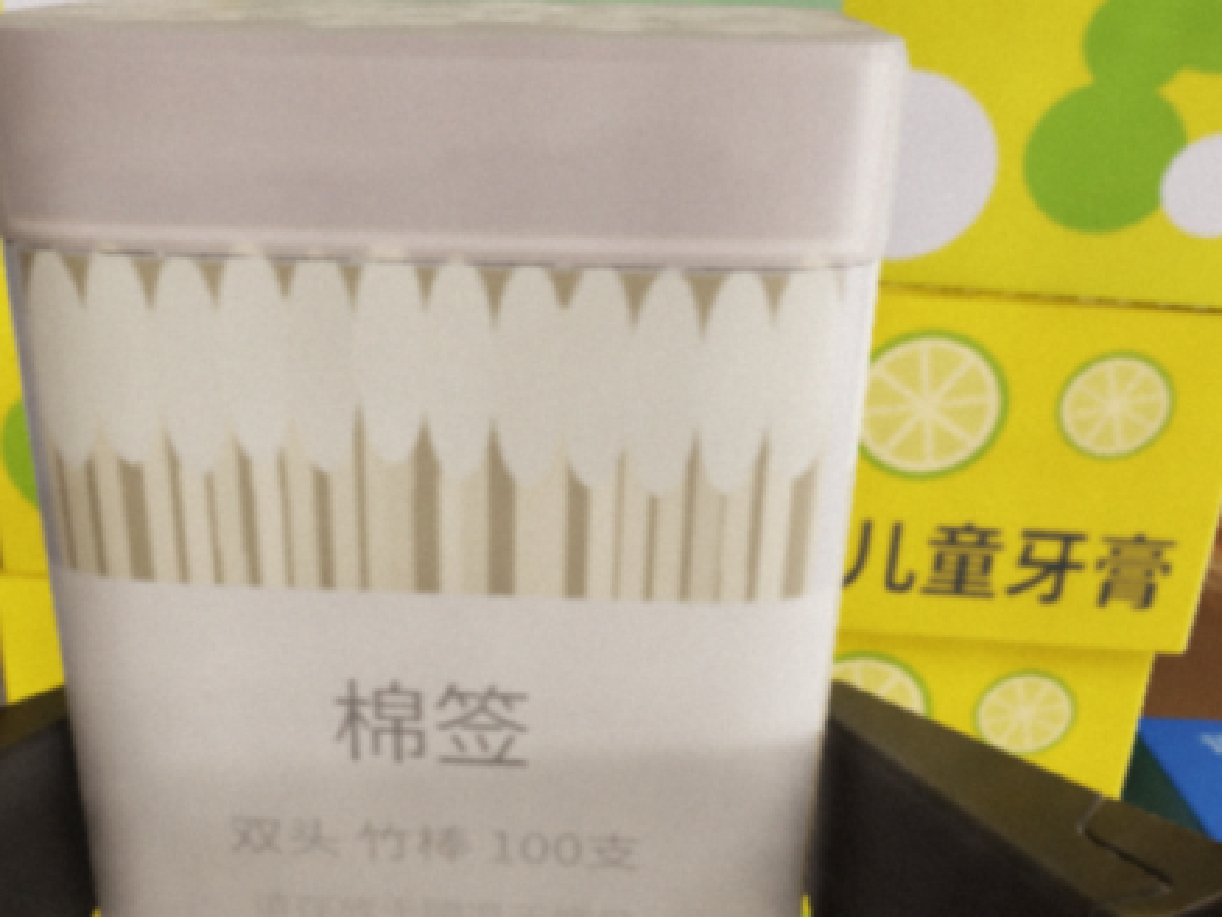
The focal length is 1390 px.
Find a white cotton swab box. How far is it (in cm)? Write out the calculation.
Location: (462, 691)
Opposite edges: (64, 677), (827, 694)
Size in the image = sqrt((827 - 64)^2 + (694 - 677)^2) = 763 px
True size: about 5.4 cm
Distance from the camera = focal length * true size / size in the image = 1390 * 5.4 / 763 = 9.8 cm
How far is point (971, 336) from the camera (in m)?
0.151
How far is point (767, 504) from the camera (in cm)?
9.0
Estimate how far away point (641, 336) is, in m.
0.085
